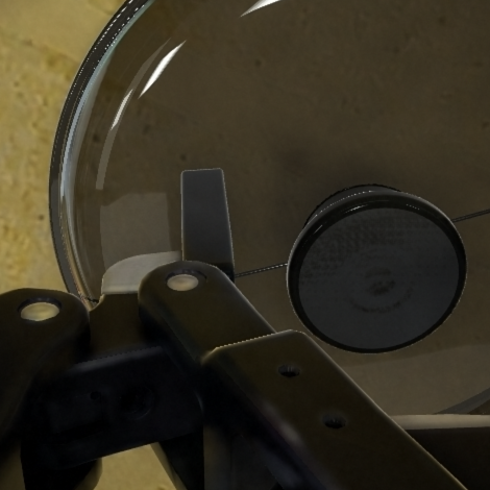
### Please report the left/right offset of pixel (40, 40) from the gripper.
Left by 6.2 cm.

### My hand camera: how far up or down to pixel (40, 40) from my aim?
Up by 2.4 cm.

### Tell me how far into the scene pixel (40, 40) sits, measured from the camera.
17.8 cm.

